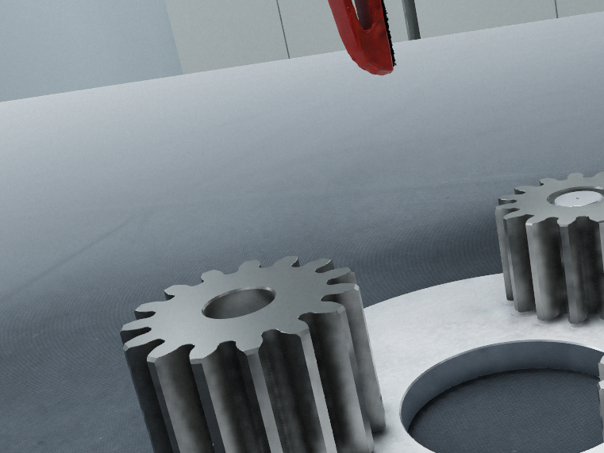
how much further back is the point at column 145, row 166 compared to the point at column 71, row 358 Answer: 10.1 inches
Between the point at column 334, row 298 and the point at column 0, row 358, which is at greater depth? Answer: the point at column 0, row 358
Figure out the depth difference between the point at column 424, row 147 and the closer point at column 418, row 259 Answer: 5.6 inches
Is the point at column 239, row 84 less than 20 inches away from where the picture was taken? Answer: no
